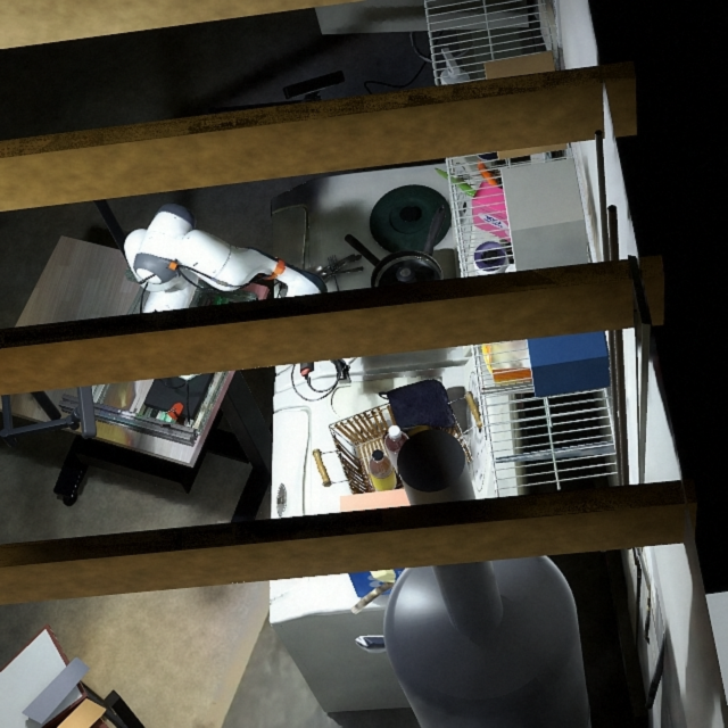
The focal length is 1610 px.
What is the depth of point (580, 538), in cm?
258.4
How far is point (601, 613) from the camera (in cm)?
505.3
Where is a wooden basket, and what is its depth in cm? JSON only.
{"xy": [327, 484], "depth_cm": 423.9}
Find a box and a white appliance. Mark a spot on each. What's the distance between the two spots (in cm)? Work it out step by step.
Box: pixel (549, 198), depth ≈ 364.8 cm
White appliance: pixel (284, 487), depth ≈ 446.3 cm
Gap across the image ≈ 96.3 cm
Depth gap = 446.3 − 364.8 = 81.5 cm
Distance = √(gap across the image² + depth gap²) = √(96.3² + 81.5²) = 126.2 cm
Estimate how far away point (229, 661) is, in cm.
517.2
